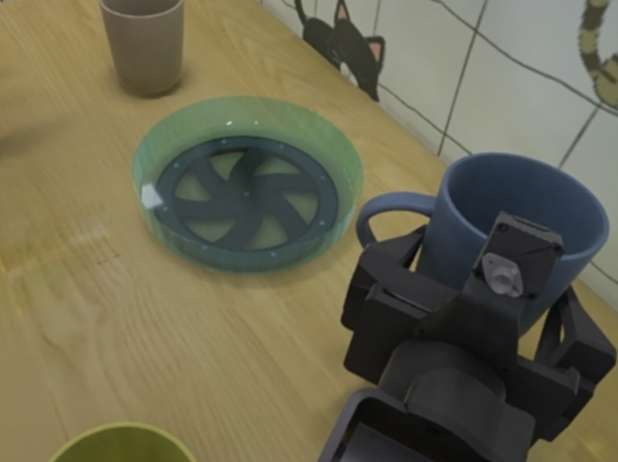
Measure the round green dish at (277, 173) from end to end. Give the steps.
Physical span ≈ 21.2 cm
Opposite edges: (133, 185), (362, 185)
Span in pixels = 362 - 133 = 229 px
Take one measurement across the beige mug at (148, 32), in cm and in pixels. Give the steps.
Physical span ≈ 8.2 cm
Opposite edges: (108, 42), (183, 25)
Span in pixels = √((183 - 108)² + (42 - 25)²) = 77 px
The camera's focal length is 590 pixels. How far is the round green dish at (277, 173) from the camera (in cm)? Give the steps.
Depth = focal length · physical span / span in pixels = 590 · 21.2 / 229 = 54.6 cm
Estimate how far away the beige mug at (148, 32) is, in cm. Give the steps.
Depth = focal length · physical span / span in pixels = 590 · 8.2 / 77 = 62.8 cm
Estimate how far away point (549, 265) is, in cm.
22.3
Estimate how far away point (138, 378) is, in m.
0.44
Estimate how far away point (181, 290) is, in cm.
49.3
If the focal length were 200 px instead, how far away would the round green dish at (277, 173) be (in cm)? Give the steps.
Depth = focal length · physical span / span in pixels = 200 · 21.2 / 229 = 18.5 cm
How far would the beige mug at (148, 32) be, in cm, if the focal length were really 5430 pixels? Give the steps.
Depth = focal length · physical span / span in pixels = 5430 · 8.2 / 77 = 578.3 cm
